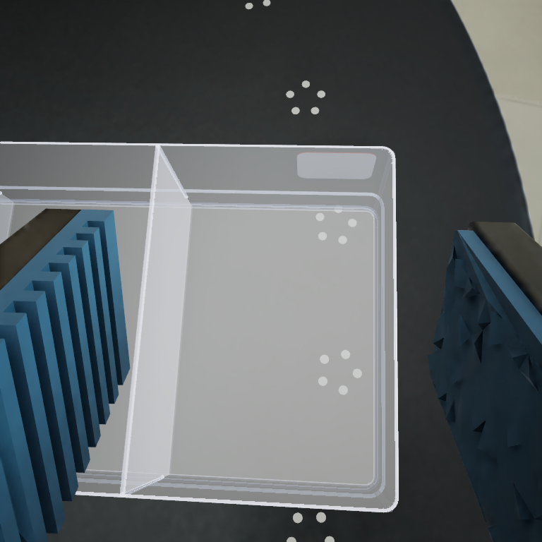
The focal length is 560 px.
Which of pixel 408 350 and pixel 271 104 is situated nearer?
pixel 408 350

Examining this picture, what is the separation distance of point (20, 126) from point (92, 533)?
0.158 meters

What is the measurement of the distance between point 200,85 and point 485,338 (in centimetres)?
19.5

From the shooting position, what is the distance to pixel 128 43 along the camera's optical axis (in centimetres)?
23.5

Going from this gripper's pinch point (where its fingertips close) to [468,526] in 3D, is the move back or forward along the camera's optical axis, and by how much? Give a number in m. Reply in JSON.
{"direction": "forward", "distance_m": 0.107}

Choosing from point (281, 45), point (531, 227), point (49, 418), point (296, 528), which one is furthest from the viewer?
point (281, 45)

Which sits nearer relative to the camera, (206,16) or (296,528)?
(296,528)

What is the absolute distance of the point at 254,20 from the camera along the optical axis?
0.234 metres

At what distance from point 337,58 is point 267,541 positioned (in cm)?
18.2

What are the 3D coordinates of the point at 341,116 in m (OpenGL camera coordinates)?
(0.028, 0.061, -0.221)

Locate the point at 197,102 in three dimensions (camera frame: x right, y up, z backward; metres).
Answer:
(-0.030, 0.068, -0.226)

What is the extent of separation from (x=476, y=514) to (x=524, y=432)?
0.157m

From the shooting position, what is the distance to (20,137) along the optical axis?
227mm

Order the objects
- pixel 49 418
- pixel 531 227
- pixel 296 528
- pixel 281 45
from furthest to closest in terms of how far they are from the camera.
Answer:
pixel 281 45
pixel 531 227
pixel 296 528
pixel 49 418

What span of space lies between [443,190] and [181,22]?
0.129 meters

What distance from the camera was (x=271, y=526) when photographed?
186mm

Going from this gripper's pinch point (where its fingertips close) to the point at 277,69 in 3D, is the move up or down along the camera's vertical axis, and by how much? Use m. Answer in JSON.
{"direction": "up", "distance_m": 0.085}

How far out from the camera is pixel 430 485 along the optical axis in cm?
18.6

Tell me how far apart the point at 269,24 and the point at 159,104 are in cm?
5.7

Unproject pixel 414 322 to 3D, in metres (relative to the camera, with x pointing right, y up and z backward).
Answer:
(0.051, -0.018, -0.199)

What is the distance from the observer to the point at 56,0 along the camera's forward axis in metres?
0.243

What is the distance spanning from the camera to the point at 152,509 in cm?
18.9

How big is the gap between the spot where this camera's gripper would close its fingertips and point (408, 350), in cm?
13.3

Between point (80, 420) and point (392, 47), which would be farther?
point (392, 47)

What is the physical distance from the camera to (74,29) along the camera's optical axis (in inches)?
9.38

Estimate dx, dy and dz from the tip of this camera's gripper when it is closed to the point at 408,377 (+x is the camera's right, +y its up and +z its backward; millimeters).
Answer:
(47, -33, -119)

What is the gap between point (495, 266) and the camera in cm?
6.0
